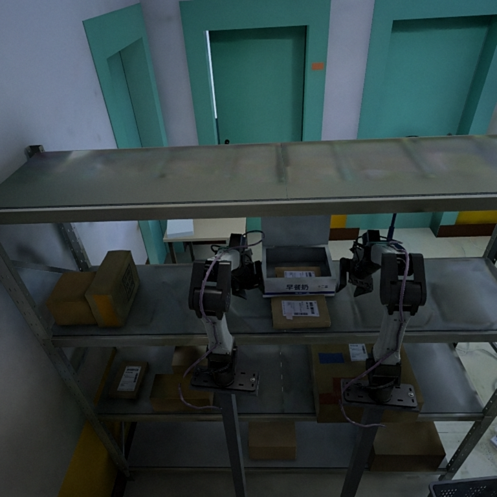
Operator: Distance, the flat brown box @ (131,386) to the grey metal rack @ (231,173)? Round it.
Robot: about 1.2 m
Operator: which of the flat brown box @ (131,386) and the grey metal rack @ (231,173) does the camera see from farther away
Robot: the flat brown box
Operator: How far back from the lens is the brown box @ (121,280)? Round it.
Robot: about 1.3 m
Operator: Looking at this picture, how long is the brown box @ (121,280)? Round it.
Robot: about 0.3 m
